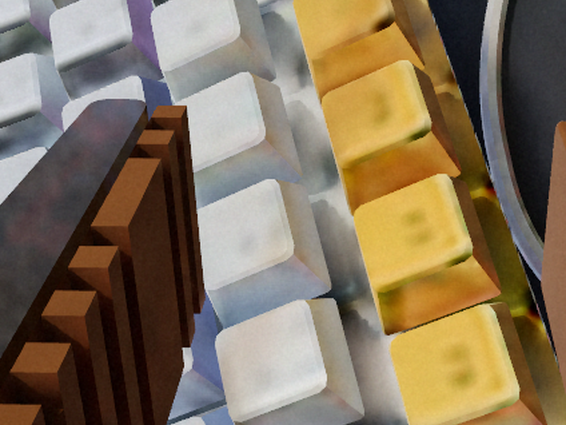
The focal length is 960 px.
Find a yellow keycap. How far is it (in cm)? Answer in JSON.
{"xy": [483, 357], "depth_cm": 11.3}
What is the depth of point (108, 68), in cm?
15.4
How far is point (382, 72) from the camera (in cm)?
13.2
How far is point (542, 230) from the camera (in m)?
0.155
